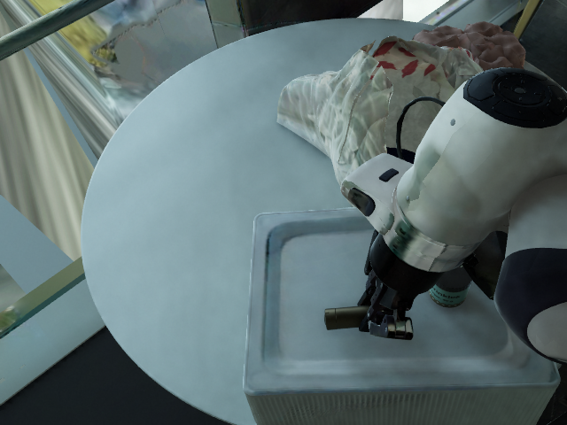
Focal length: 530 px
> Which is nearest the camera out of the spot at (487, 34) and the bronze torch at (357, 312)?
The bronze torch at (357, 312) is in front.
> Tell me if the spot at (518, 266) is beyond 200 millimeters from the camera. Answer yes or no.
Yes
> how much farther is the spot at (347, 54) compared to the spot at (315, 264)
518 millimeters more distance.
> What distance separates the spot at (323, 157) from the camera?
Roughly 1052 millimeters.
> In this photo, does the spot at (255, 231) lie less than 1000 millimeters from the point the shot was taken from? Answer yes or no.
Yes
> I'd like the distance from the camera to the spot at (268, 365).
Estimated at 638 millimeters.
> How far does the spot at (487, 34) sit from the bronze torch at (357, 312)?
Best guess: 774 millimeters.
